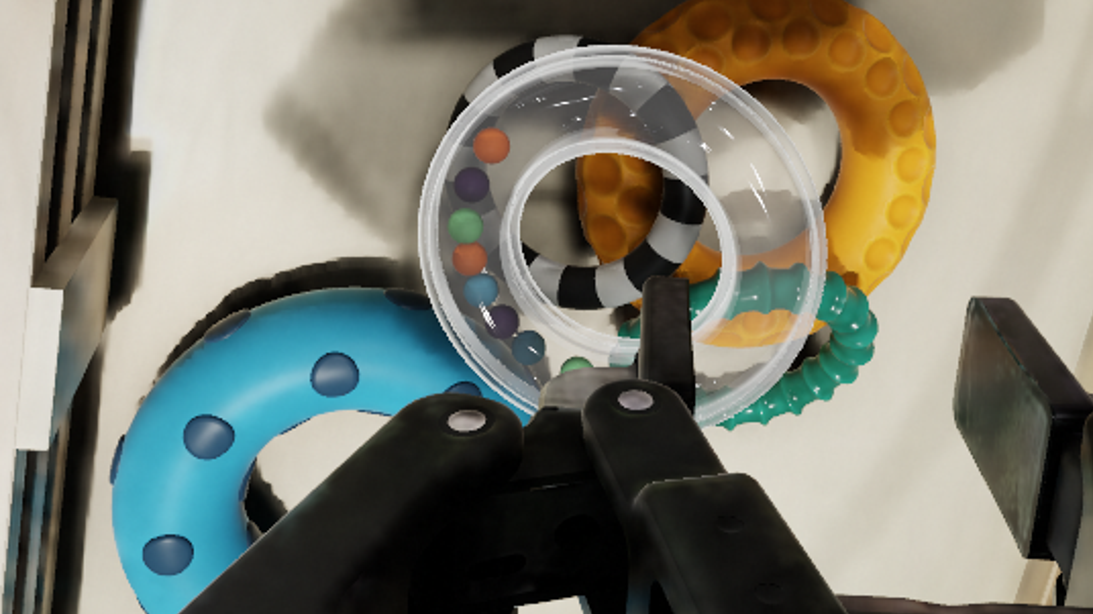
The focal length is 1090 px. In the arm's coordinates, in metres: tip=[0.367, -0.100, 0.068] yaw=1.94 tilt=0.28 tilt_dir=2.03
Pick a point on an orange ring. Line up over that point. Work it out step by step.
Orange ring: at (731, 19)
Where the gripper would land: (741, 253)
Error right in the image ≈ 0.009 m
Error up in the image ≈ 0.038 m
Image right, in the arm's axes = (cos(yaw), sin(yaw)) = (cos(1.94), sin(1.94)) = (-0.361, 0.933)
Image up, in the arm's axes = (-sin(yaw), cos(yaw)) = (-0.933, -0.361)
Move = error right × image right + error up × image up = 0.009 × (-0.361, 0.933) + 0.038 × (-0.933, -0.361) = (-0.039, -0.005) m
Target = tip + move = (0.367, -0.100) + (-0.039, -0.005) = (0.328, -0.105) m
Length of the move = √((-0.039)² + (-0.005)²) = 0.039 m
Lined up before the move (within 0.02 m)? 0.039 ≥ 0.02, so no
